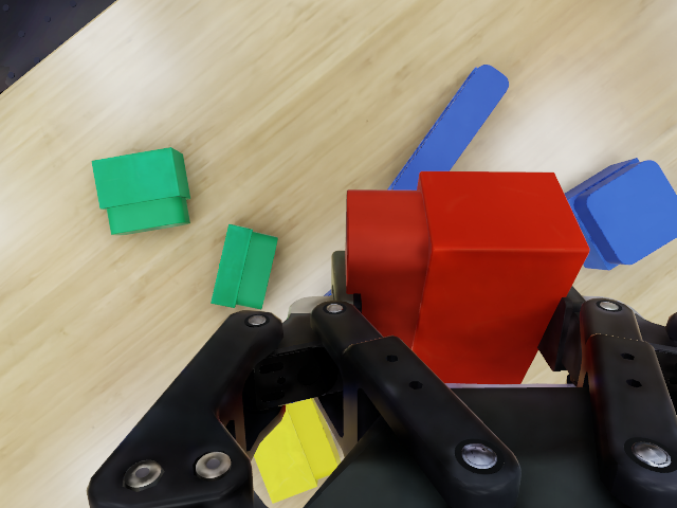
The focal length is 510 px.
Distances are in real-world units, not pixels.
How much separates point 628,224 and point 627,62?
0.498 ft

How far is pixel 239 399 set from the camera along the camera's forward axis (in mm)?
103

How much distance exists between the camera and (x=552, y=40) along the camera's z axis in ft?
1.393

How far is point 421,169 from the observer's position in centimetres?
38.7

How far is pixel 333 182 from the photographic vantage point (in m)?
0.427

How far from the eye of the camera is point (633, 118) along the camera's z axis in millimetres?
426

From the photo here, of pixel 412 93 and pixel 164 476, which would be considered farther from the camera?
pixel 412 93

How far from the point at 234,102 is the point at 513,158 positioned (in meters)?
0.237

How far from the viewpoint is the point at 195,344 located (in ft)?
1.408

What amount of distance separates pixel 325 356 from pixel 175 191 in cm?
30.8

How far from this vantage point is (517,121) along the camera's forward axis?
0.426 m

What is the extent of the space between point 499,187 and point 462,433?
7.9cm

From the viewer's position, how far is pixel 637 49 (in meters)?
0.425

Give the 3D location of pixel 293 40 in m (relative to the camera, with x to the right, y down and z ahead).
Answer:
(-0.037, -0.176, 0.424)

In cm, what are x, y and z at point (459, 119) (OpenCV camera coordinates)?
(9.1, -10.2, 38.6)

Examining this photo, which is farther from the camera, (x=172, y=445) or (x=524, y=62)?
(x=524, y=62)

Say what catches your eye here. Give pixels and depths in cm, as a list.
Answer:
- small green toy brick (241,277): 39.7 cm
- long blue toy brick (469,120): 38.6 cm
- large green toy brick (133,203): 39.7 cm

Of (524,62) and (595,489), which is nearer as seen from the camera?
(595,489)
